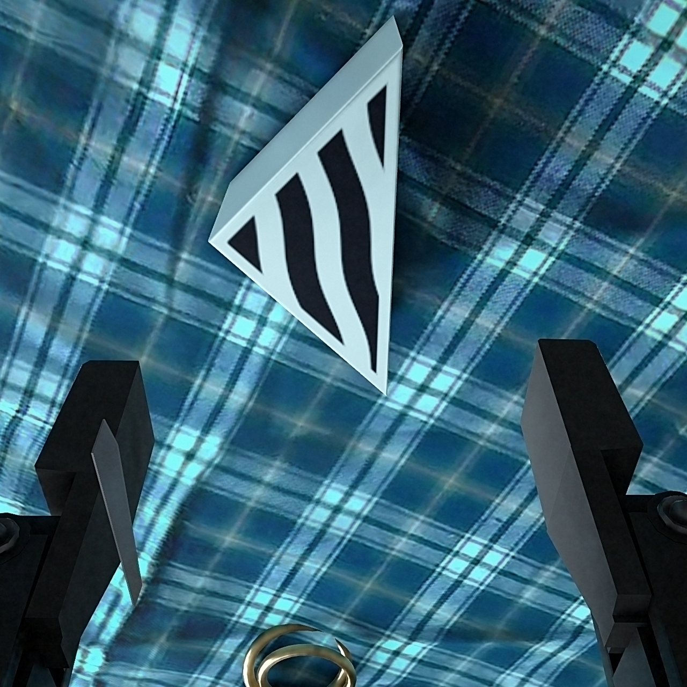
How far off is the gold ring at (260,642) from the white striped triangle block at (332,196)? 5.3 inches.
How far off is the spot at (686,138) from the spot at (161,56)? 3.6 inches.
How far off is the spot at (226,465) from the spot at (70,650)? 4.0 inches.
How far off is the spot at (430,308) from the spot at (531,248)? 0.9 inches.
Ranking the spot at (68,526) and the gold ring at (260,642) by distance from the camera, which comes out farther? The gold ring at (260,642).
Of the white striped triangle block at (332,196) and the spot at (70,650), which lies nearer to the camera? The spot at (70,650).
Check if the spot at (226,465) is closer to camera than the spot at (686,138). Nope.
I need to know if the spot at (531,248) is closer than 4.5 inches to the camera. Nope.
